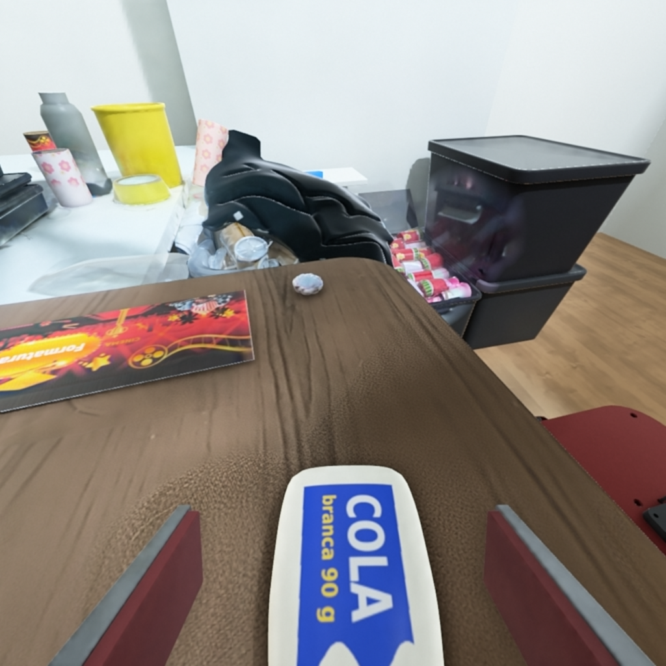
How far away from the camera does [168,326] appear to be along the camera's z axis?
0.771 feet

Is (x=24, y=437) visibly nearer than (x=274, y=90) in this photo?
Yes

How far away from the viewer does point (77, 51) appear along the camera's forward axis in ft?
3.565

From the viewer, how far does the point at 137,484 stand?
0.147 m

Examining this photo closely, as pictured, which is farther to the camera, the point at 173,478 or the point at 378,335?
the point at 378,335

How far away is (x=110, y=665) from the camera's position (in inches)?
2.10

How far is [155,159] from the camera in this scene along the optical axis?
27.45 inches

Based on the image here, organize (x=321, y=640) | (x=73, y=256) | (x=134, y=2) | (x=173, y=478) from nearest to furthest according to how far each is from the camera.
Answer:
1. (x=321, y=640)
2. (x=173, y=478)
3. (x=73, y=256)
4. (x=134, y=2)

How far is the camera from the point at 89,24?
1.055m

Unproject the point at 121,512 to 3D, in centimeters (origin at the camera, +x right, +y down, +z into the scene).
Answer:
(-9.4, 8.0, 13.7)

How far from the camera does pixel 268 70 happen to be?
1.015 metres

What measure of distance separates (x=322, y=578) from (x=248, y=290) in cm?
22.7

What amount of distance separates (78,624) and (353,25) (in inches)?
56.03

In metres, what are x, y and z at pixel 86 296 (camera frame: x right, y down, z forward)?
(-0.220, -0.032, 0.274)

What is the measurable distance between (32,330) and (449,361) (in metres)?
0.309

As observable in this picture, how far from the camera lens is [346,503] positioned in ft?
0.386

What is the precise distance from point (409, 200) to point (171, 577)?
150.0 centimetres
